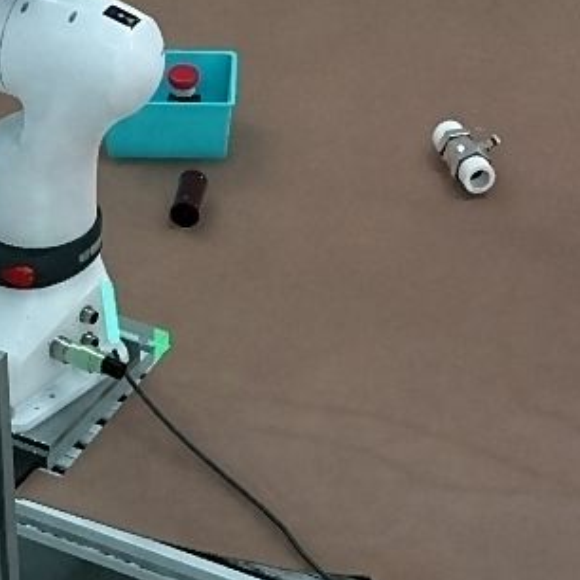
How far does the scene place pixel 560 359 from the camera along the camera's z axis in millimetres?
2857

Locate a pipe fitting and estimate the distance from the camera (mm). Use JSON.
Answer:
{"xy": [459, 154], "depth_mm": 3082}

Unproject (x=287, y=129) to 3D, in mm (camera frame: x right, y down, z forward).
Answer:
(-3, -174, 3189)

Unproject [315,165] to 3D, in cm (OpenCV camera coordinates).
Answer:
(2.7, -13.3, 313.2)

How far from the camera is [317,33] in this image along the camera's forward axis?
3357mm

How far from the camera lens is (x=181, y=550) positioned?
2638 mm

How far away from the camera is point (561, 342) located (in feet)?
9.45

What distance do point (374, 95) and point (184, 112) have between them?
0.838 feet

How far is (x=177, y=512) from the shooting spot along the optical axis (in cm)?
266.2

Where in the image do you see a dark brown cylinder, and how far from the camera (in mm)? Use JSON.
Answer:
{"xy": [186, 190], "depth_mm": 3034}

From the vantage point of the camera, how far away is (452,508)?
267.0 centimetres

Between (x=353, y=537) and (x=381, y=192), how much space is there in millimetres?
562

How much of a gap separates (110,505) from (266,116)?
67.8cm

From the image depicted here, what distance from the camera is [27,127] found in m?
2.64

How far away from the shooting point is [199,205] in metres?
3.03

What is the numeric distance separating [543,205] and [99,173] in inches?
18.56

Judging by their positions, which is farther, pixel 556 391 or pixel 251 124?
pixel 251 124
